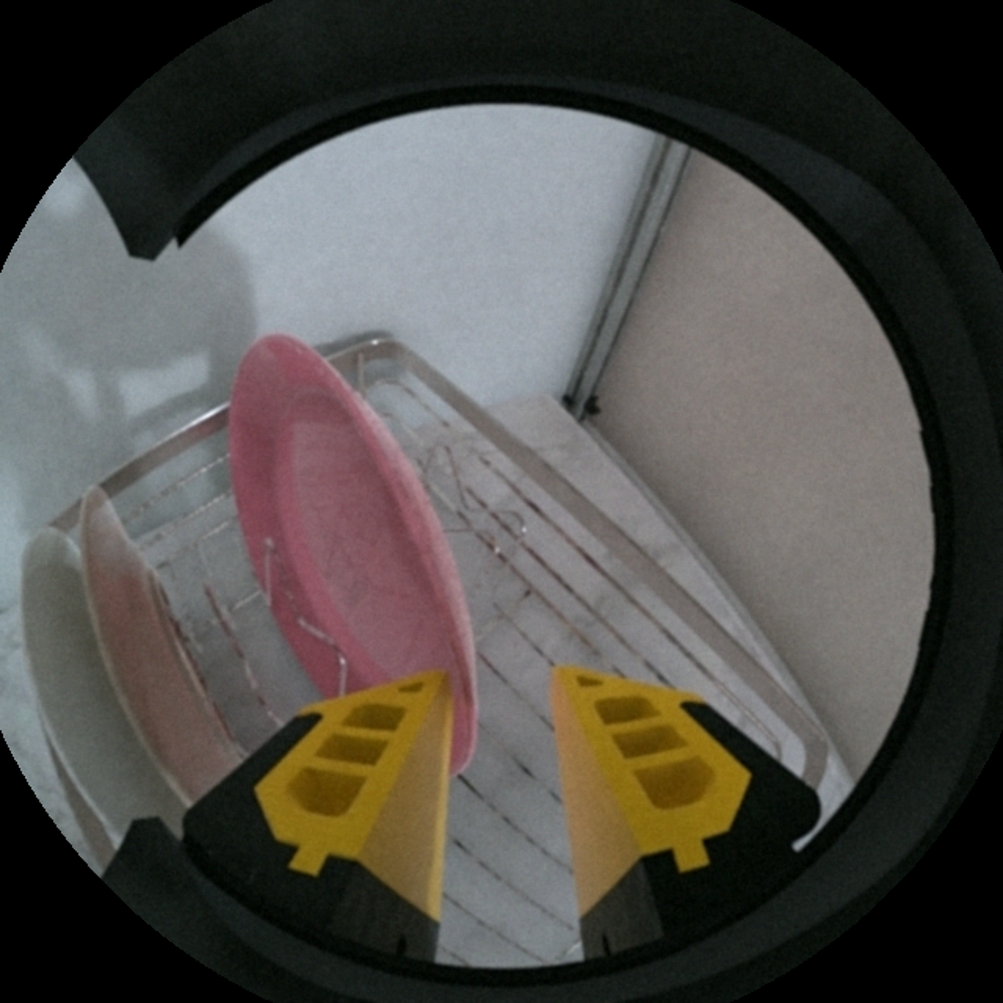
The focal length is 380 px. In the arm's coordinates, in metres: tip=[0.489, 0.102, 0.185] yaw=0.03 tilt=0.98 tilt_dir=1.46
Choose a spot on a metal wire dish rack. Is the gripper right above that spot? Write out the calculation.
Metal wire dish rack: pixel (789, 712)
Going straight down, the gripper lands at: (456, 716)
Offset right in the picture: about 0.165 m
Offset up in the picture: about -0.029 m
Picture right, in the arm's axes = (cos(yaw), sin(yaw)) = (cos(0.03), sin(0.03)) = (1.000, 0.030)
Picture up, in the arm's axes = (-sin(yaw), cos(yaw)) = (-0.030, 1.000)
Move = offset right * picture right + offset up * picture up = 0.165 * (1.000, 0.030) + (-0.029) * (-0.030, 1.000) = (0.166, -0.024) m
New position = tip + move = (0.489, 0.102) + (0.166, -0.024) = (0.655, 0.078) m
Distance to move = sqrt(0.166^2 + (-0.024)^2) = 0.168 m
Lined up (within 0.02 m)? 0.168 >= 0.02, so no
